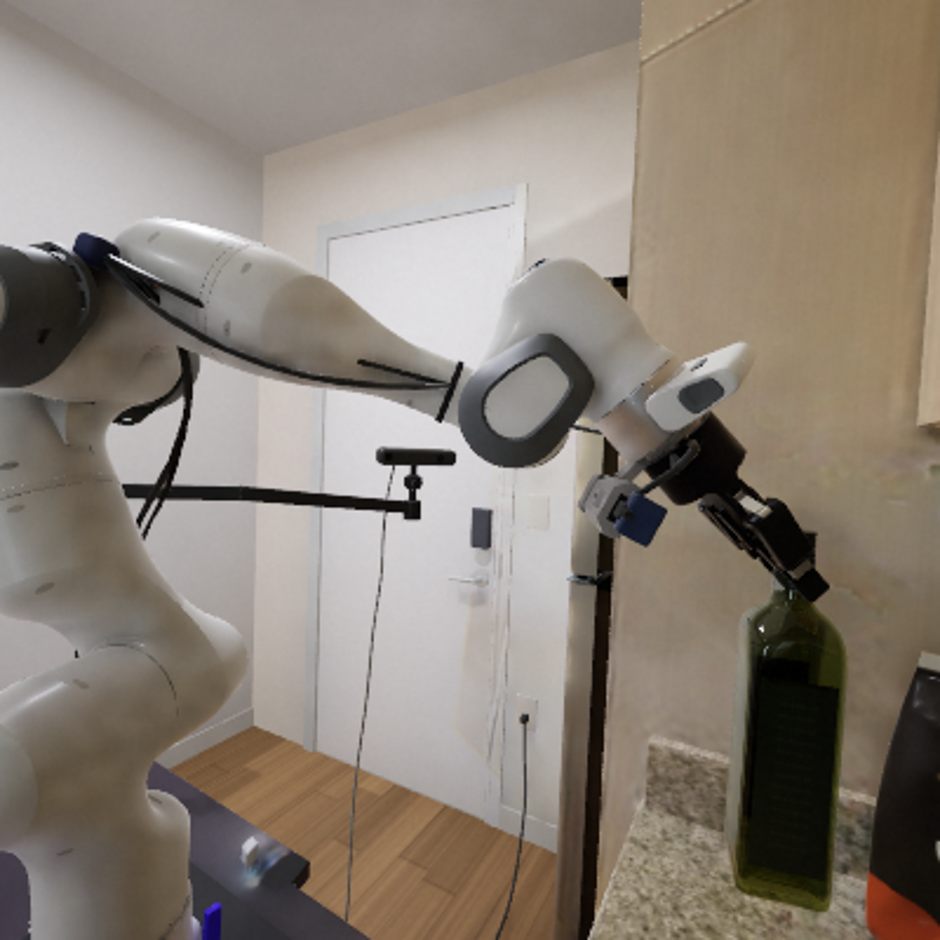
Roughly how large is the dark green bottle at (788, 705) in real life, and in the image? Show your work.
True size ≈ 25.1 cm
Edge pixels: (775, 902), (797, 592)
Apparent size = √((797 − 775)² + (902 − 592)²) = 311 px
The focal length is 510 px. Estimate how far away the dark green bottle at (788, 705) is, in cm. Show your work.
Depth = focal length × true size ÷ apparent size = 510 × 25.1 ÷ 311 = 41.2 cm
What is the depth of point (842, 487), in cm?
67.7
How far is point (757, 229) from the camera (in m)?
0.715
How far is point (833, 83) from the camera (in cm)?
67.2
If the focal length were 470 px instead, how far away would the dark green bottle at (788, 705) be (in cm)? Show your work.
Depth = focal length × true size ÷ apparent size = 470 × 25.1 ÷ 311 = 37.9 cm
